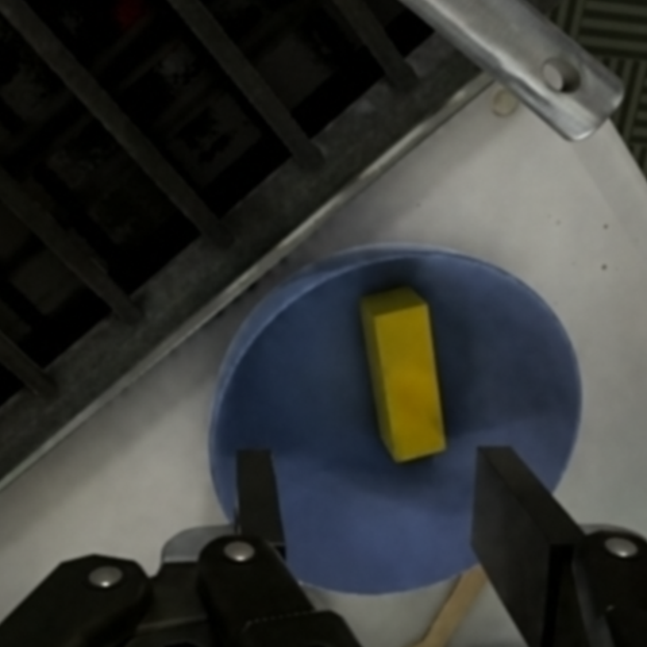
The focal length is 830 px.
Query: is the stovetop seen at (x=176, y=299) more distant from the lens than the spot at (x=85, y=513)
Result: no
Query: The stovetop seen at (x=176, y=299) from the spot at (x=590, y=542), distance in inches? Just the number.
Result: 10.2
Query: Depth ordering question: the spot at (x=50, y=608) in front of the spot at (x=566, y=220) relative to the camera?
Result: yes
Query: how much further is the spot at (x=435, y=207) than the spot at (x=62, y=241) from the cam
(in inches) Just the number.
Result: 2.9
